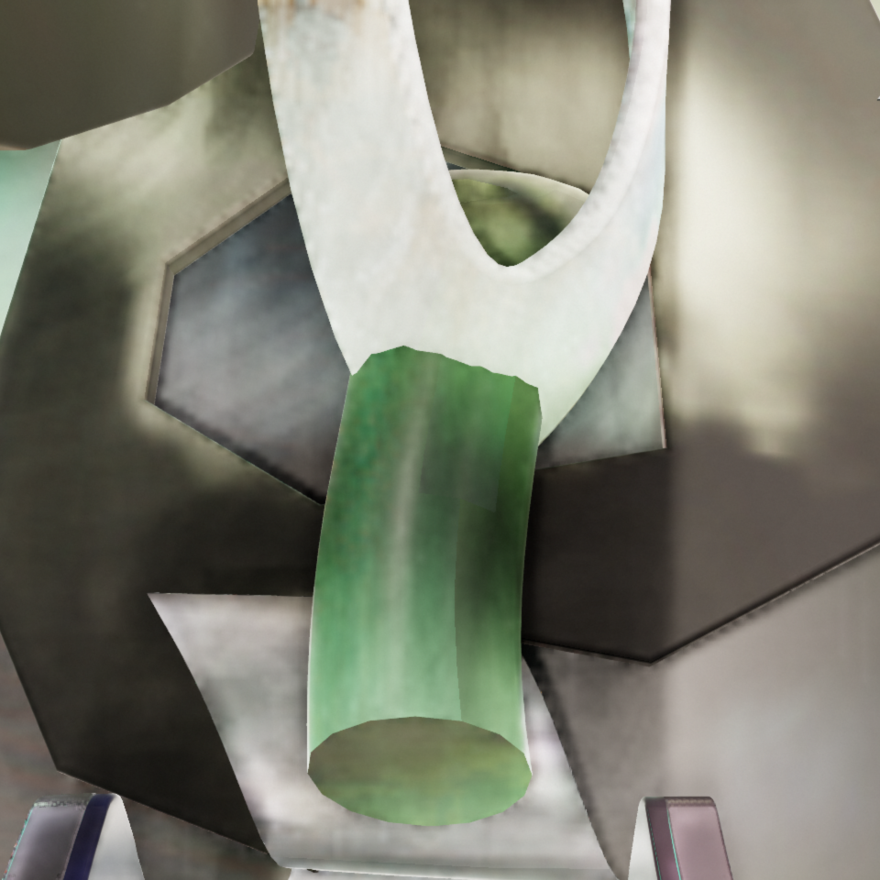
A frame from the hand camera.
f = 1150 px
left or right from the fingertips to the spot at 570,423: right
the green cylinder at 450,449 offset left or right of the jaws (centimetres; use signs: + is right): 0.7
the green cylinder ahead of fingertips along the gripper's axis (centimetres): 3.7
